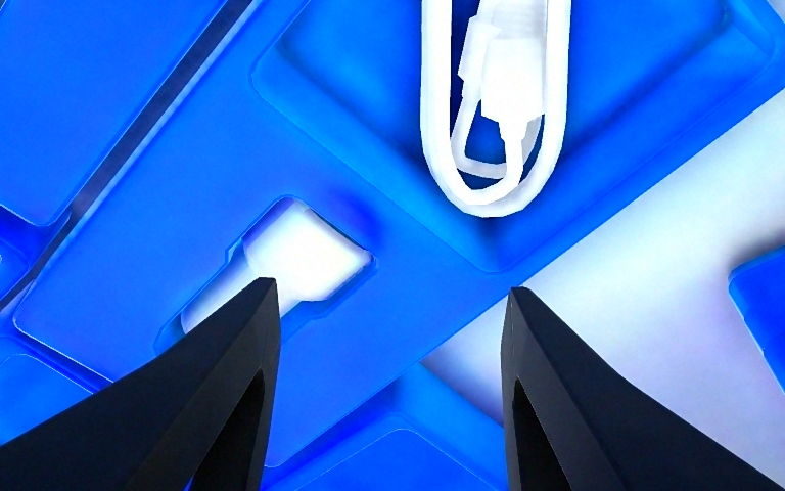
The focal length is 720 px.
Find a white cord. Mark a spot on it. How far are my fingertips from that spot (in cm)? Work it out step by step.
Where the fingertips would meet: at (391, 312), depth ≈ 11.7 cm
White cord: at (525, 70), depth ≈ 14.1 cm
Ahead = object depth - fingertip depth = 14.1 - 11.7 = 2.4 cm
Right of the fingertips ≈ 2.6 cm
Down from the fingertips ≈ -4.5 cm
Distance = √(ahead² + right² + down²) = √(2.4² + 2.6² + (-4.5)²) = 5.7 cm
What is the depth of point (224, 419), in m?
0.086
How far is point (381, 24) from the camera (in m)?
0.146
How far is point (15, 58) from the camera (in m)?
0.131
